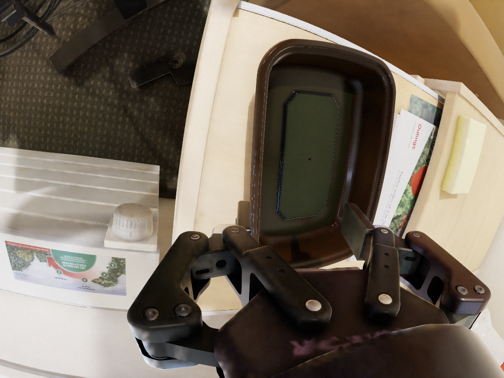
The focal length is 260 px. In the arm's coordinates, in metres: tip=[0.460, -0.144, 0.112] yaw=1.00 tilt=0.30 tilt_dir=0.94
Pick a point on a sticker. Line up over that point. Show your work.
Sticker: pixel (67, 275)
Going straight down, the gripper lands at: (257, 172)
Error right in the image ≈ -0.264 m
Error up in the image ≈ -0.172 m
Image right, in the arm's axes = (cos(yaw), sin(yaw)) = (cos(1.00), sin(1.00)) = (0.540, 0.841)
Image up, in the arm's axes = (-sin(yaw), cos(yaw)) = (-0.841, 0.540)
Move = error right · image right + error up · image up = -0.264 · (0.540, 0.841) + (-0.172) · (-0.841, 0.540) = (0.002, -0.315) m
Goal = tip + move = (0.460, -0.144) + (0.002, -0.315) = (0.462, -0.459) m
Distance to move = √(0.002² + (-0.315)²) = 0.315 m
Lined up before moving (within 0.02 m)? 0.315 ≥ 0.02, so no
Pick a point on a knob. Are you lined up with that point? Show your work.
Knob: pixel (125, 224)
Going straight down, the gripper lands at: (257, 172)
Error right in the image ≈ -0.152 m
Error up in the image ≈ -0.099 m
Image right, in the arm's axes = (cos(yaw), sin(yaw)) = (cos(1.00), sin(1.00)) = (0.540, 0.841)
Image up, in the arm's axes = (-sin(yaw), cos(yaw)) = (-0.841, 0.540)
Move = error right · image right + error up · image up = -0.152 · (0.540, 0.841) + (-0.099) · (-0.841, 0.540) = (0.001, -0.181) m
Goal = tip + move = (0.460, -0.144) + (0.001, -0.181) = (0.461, -0.325) m
Distance to move = √(0.001² + (-0.181)²) = 0.181 m
Lined up (within 0.02 m)? 0.181 ≥ 0.02, so no
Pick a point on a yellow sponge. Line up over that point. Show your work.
Yellow sponge: pixel (455, 173)
Going straight down, the gripper lands at: (257, 172)
Error right in the image ≈ 0.281 m
Error up in the image ≈ 0.001 m
Image right, in the arm's axes = (cos(yaw), sin(yaw)) = (cos(1.00), sin(1.00)) = (0.540, 0.841)
Image up, in the arm's axes = (-sin(yaw), cos(yaw)) = (-0.841, 0.540)
Move = error right · image right + error up · image up = 0.281 · (0.540, 0.841) + 0.001 · (-0.841, 0.540) = (0.151, 0.237) m
Goal = tip + move = (0.460, -0.144) + (0.151, 0.237) = (0.611, 0.093) m
Distance to move = √(0.151² + 0.237²) = 0.281 m
Lined up before moving (within 0.02 m)? 0.281 ≥ 0.02, so no
